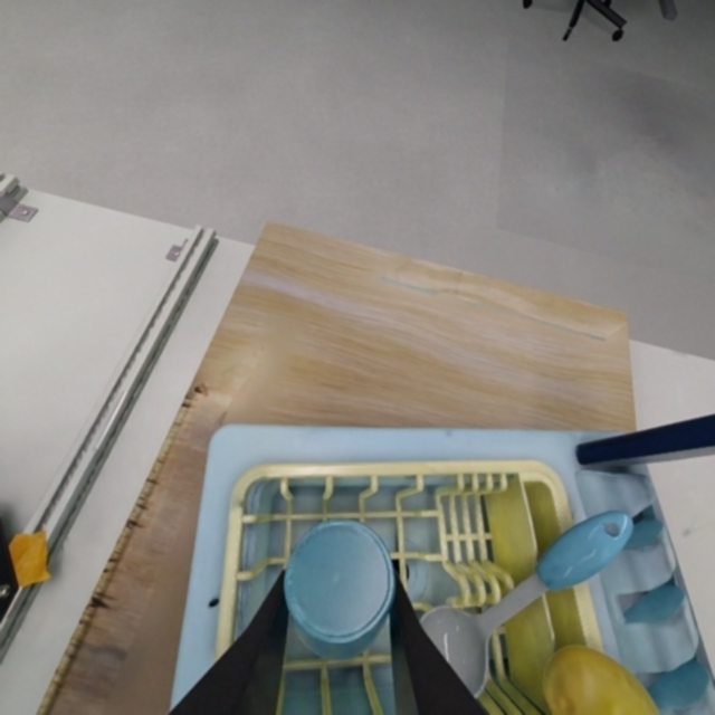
[INFO] excess range of the yellow dish rack located at (533, 513) relative to the teal cup located at (345, 623): 116 mm
[INFO] estimated depth of pixel (642, 552): 184 mm
[INFO] the spoon located at (570, 570) range from camera: 171 mm
[INFO] closest between pixel (372, 169) and pixel (6, 631): pixel (6, 631)
